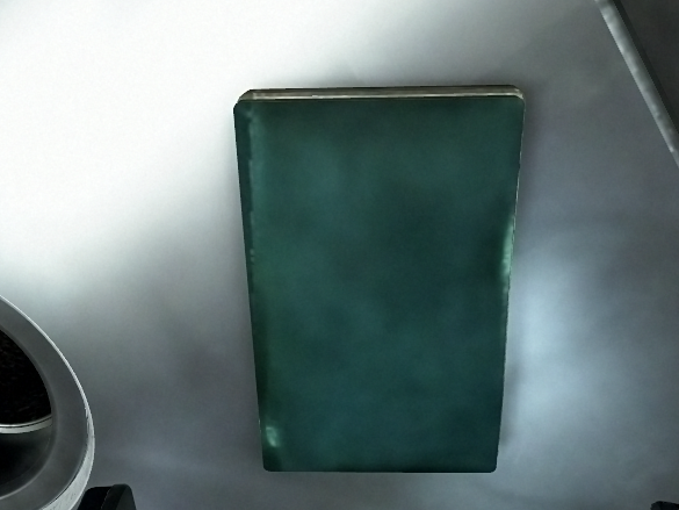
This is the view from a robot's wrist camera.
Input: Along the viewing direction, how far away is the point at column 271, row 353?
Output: ~0.186m
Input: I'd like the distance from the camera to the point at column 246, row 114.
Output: ~0.159m
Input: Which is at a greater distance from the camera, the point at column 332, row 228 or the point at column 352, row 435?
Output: the point at column 352, row 435
